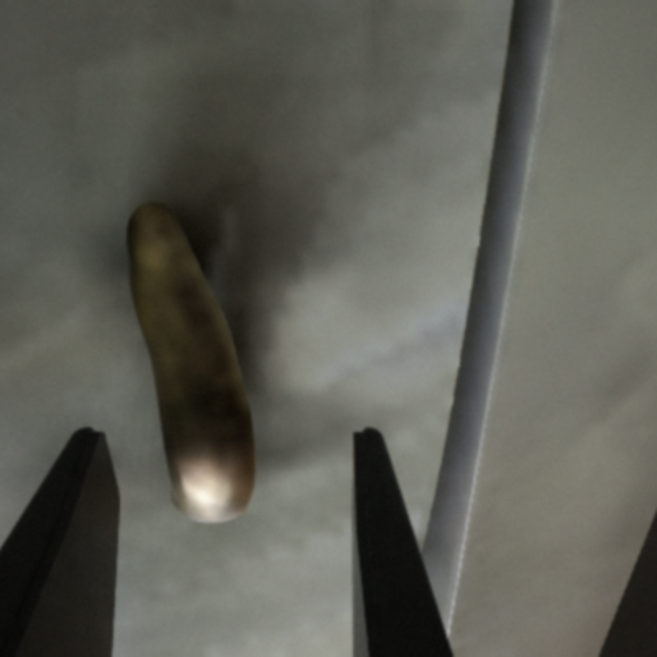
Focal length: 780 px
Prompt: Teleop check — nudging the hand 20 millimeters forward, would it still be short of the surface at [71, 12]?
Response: no

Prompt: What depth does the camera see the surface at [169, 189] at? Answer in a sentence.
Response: I'd estimate 78 millimeters.

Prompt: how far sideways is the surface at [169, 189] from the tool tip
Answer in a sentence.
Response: It's 5 millimeters left.

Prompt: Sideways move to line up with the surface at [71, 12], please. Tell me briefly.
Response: Maybe 11 millimeters left.

